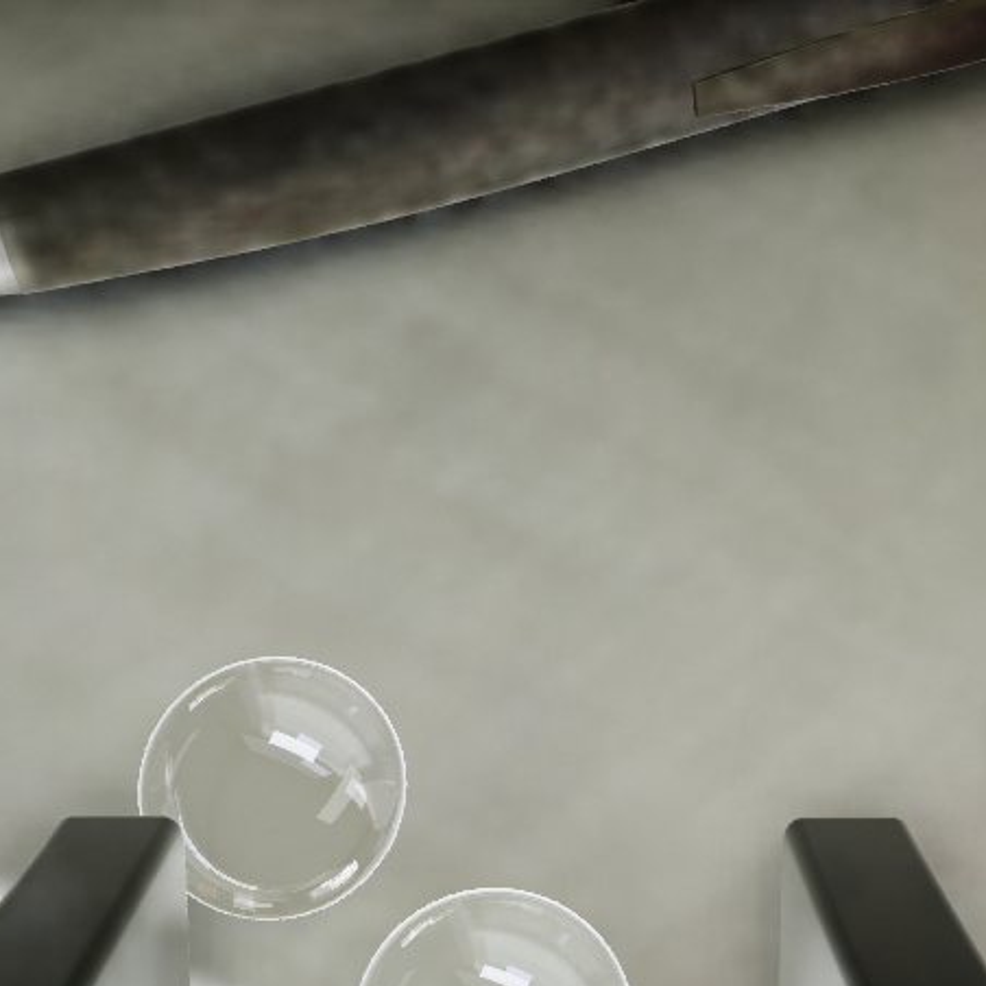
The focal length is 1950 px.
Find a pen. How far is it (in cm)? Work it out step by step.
Position in the image: (749, 53)
Edge pixels: (405, 63), (442, 204)
Apparent span = sqrt((442 - 405)^2 + (204 - 63)^2) = 146 px
Actual span ≈ 1.1 cm
Distance = focal length * actual span / apparent span = 1950 * 1.1 / 146 = 14.7 cm
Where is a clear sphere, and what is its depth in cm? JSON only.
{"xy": [507, 976], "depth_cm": 13.1}
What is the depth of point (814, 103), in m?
0.160
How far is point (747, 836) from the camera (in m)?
0.142
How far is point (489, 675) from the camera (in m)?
0.146
